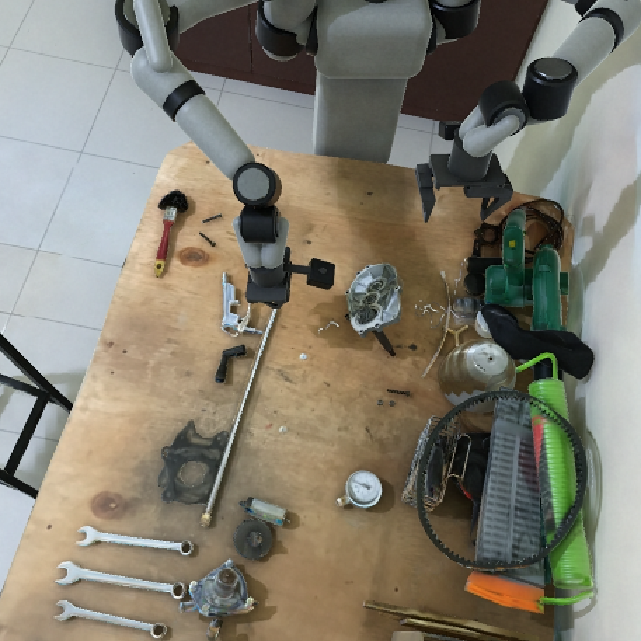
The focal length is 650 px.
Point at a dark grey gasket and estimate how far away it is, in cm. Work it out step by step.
Pixel: (183, 452)
Opposite edges: (177, 500), (197, 433)
Size in pixels = sqrt((197 - 177)^2 + (500 - 433)^2) = 70 px
Physical size ≈ 11.5 cm
Distance = focal length * physical size / size in pixels = 650 * 11.5 / 70 = 106.8 cm
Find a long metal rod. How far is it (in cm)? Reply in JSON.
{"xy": [202, 522], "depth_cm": 105.2}
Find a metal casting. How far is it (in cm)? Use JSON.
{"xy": [376, 291], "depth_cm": 122.3}
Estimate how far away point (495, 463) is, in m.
1.049
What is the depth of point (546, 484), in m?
1.000
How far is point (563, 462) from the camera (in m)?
1.005
